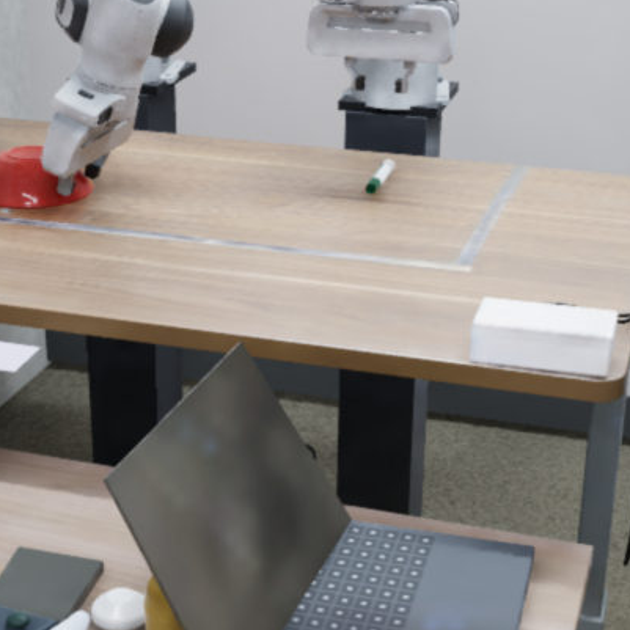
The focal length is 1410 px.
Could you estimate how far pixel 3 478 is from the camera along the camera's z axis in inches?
60.92

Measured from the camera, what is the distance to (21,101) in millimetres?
3241

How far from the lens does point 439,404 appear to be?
3.28 meters

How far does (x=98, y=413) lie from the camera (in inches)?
108.12

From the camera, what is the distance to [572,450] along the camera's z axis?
317.3 cm

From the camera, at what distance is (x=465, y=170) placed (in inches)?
81.41

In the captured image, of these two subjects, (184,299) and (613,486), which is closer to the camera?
(184,299)

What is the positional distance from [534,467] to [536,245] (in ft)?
4.63

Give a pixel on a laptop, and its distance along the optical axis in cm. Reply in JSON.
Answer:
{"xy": [308, 596], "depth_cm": 130.8}

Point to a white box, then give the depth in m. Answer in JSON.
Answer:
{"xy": [501, 321], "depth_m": 1.416}

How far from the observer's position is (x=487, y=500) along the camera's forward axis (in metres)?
2.96

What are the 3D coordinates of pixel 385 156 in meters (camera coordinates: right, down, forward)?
(0.107, -0.240, 2.132)

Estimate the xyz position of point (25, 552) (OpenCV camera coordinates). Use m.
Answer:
(-0.285, 0.234, 1.384)

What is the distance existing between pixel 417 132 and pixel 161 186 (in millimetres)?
563

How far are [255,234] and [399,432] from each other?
2.904ft

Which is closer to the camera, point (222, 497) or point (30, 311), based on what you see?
point (222, 497)

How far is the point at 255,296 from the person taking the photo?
1.59m

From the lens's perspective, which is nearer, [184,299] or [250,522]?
[250,522]

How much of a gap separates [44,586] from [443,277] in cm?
60.5
